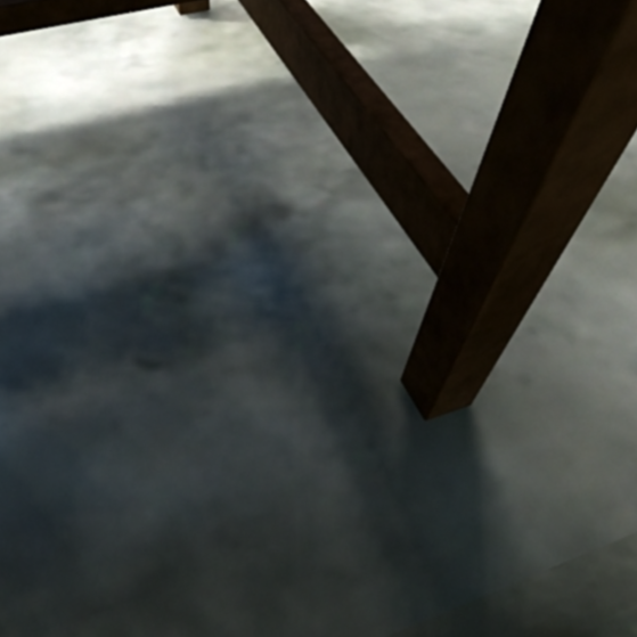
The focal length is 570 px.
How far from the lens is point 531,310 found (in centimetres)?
79.5

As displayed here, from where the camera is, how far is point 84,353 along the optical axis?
0.689 m

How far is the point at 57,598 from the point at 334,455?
1.069 ft

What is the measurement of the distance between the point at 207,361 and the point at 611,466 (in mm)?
481

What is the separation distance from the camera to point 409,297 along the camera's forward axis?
793 millimetres

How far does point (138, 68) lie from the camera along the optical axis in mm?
1110

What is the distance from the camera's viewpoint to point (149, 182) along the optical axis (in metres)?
0.909

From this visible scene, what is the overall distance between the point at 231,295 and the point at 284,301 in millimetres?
71

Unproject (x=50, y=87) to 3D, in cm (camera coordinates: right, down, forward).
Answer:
(-47.9, -38.8, 105.7)

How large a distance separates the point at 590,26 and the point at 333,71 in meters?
0.385

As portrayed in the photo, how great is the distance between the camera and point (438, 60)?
1.184 meters

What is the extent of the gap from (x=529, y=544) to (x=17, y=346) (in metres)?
0.641

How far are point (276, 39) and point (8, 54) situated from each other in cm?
59.4

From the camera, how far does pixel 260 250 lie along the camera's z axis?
0.831 meters

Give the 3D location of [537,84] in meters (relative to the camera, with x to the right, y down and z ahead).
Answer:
(0.135, -0.139, 0.414)

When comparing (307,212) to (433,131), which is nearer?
(307,212)

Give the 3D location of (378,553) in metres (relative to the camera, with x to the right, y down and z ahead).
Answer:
(0.061, 0.246, 0.556)

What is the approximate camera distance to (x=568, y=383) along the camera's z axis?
720 millimetres

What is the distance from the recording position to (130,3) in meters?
0.753
